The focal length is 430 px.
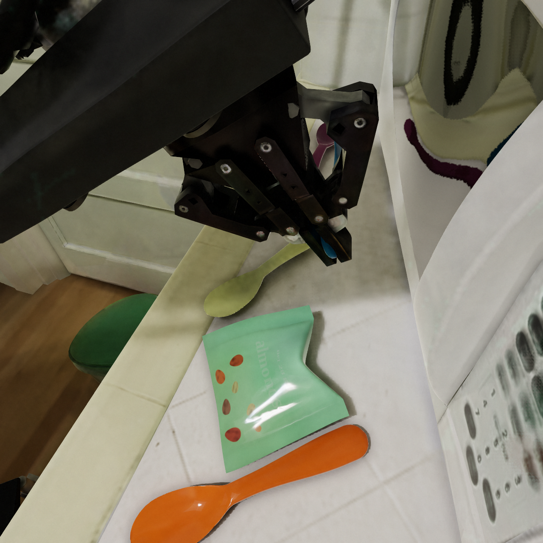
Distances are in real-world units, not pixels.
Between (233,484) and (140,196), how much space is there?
994 mm

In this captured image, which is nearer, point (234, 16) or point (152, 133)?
point (234, 16)

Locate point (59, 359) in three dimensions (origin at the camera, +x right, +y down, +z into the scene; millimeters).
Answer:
(-689, 284, 1388)

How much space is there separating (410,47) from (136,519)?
39.2 centimetres

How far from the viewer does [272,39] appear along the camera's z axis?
0.294 ft

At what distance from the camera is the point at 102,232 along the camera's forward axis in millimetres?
1353

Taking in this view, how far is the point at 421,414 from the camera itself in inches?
11.84

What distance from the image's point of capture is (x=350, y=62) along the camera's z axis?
574mm

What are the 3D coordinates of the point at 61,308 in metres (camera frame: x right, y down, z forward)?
(-0.746, 0.131, 1.522)

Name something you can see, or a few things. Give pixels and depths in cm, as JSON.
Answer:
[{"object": "green spoon", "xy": [216, 307], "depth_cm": 36.0}, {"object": "green sachet", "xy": [278, 379], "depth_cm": 29.8}, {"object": "orange spoon", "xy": [351, 445], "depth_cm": 28.0}]

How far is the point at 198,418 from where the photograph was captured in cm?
30.5

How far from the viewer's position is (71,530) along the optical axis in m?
0.258

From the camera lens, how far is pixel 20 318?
1499 millimetres

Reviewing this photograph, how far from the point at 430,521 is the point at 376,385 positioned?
0.090 meters

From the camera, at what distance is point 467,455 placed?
22.4 centimetres

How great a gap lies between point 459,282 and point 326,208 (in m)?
0.093

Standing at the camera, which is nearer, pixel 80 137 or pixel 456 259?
pixel 80 137

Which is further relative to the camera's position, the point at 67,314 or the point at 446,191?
the point at 67,314
